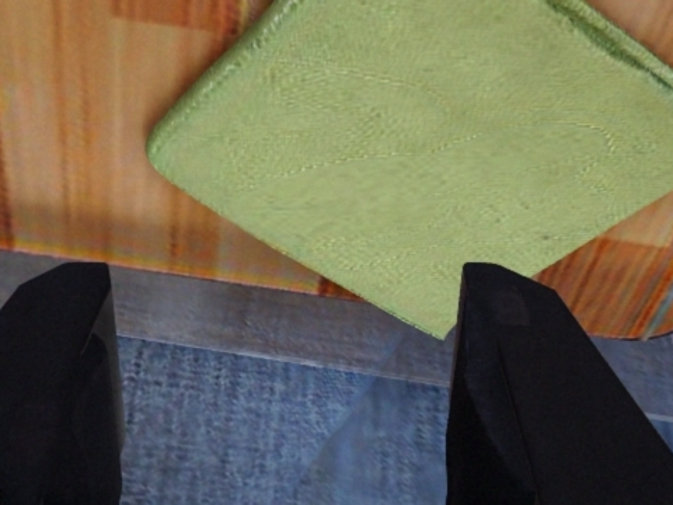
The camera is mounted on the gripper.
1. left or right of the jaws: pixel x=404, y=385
Right.
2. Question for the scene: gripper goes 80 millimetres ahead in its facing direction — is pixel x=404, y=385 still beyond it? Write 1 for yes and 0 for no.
1
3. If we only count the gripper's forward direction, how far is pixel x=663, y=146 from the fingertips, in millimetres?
Approx. 115 millimetres.
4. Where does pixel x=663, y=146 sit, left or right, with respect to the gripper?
Right.
